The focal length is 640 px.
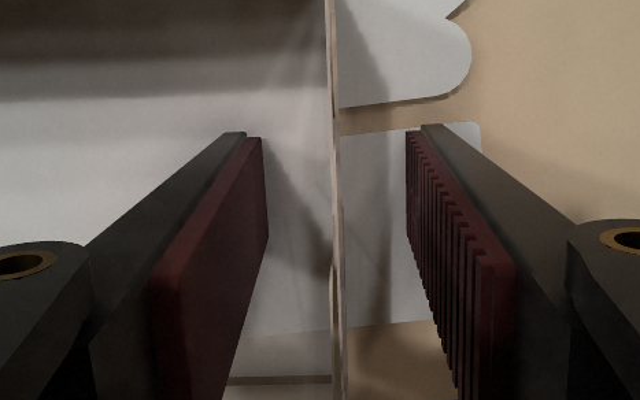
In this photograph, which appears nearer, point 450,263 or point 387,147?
point 450,263

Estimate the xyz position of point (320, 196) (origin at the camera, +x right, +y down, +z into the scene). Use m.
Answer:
(0.000, -0.001, 0.130)

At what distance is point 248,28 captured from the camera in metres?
0.121

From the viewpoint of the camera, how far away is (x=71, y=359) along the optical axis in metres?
0.045

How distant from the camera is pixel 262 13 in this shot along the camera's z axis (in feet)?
0.395

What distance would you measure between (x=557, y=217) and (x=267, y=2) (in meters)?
0.073

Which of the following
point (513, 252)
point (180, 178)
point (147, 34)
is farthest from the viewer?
point (147, 34)

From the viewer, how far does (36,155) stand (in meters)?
0.130

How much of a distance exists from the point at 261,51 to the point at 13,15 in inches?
1.86

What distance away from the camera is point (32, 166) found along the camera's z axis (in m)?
0.130

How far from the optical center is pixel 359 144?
0.127 metres

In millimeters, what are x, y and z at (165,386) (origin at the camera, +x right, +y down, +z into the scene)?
(-15, 18, 62)

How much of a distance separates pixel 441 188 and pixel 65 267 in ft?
0.168

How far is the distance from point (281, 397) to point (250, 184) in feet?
0.174

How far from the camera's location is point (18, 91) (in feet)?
0.414

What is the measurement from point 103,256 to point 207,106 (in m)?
0.067

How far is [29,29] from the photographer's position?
12.3 centimetres

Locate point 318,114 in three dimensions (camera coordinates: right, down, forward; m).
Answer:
(0.000, -0.017, 0.125)

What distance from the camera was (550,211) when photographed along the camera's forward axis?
0.070m

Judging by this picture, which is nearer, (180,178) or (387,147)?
(180,178)

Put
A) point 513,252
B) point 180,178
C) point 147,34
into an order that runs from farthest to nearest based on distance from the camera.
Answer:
point 147,34
point 180,178
point 513,252

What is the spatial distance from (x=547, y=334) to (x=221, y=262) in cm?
4.2

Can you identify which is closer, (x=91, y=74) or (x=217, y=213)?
(x=217, y=213)
